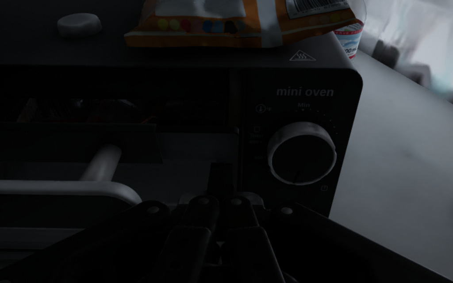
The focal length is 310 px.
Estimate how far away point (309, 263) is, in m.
0.11
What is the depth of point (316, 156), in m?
0.19
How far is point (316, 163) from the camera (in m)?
0.19
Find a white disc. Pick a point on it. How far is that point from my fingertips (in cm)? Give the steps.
Where the fingertips would meet: pixel (221, 178), depth ~ 16.3 cm
White disc: pixel (78, 20), depth ~ 21.1 cm
Forward = object depth - fingertip depth = 21.1 - 16.3 = 4.8 cm
Right of the fingertips ~ -9.9 cm
Down from the fingertips ~ -10.3 cm
Distance = sqrt(forward**2 + right**2 + down**2) = sqrt(4.8**2 + (-9.9)**2 + (-10.3)**2) = 15.1 cm
